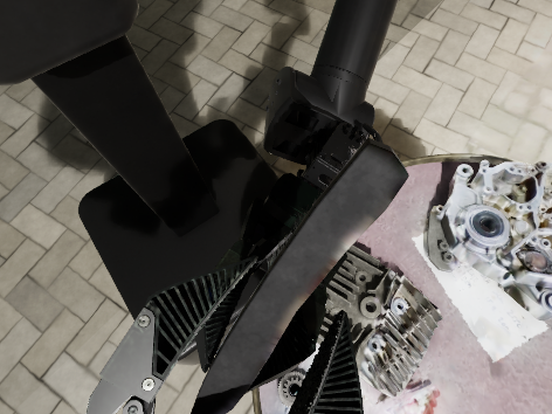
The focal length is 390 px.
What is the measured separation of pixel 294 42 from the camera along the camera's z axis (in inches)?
73.63

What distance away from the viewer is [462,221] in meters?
0.50

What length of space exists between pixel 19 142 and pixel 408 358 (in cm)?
190.5

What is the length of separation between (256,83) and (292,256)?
1.71 meters

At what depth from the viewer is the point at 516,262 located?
45.1 centimetres

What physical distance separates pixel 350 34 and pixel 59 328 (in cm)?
146.1

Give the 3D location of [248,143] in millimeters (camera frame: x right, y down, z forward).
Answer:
(-89, -215, 1324)

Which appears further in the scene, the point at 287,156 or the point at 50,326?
the point at 50,326

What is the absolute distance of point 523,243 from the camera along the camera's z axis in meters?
0.46

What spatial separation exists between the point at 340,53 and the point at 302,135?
0.364 feet

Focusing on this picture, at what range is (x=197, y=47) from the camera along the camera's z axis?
1917 millimetres

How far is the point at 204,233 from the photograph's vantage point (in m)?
1.20

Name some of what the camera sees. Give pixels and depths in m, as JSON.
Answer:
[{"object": "brush", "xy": [237, 360], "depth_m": 0.229}, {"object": "aluminium crankcase", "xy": [540, 225], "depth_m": 0.488}]

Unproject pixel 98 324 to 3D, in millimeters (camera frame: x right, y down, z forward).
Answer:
(-619, 413, 1451)

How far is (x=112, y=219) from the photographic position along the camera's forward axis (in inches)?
49.18

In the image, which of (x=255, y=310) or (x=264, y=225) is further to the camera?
(x=264, y=225)

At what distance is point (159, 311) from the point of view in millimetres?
176
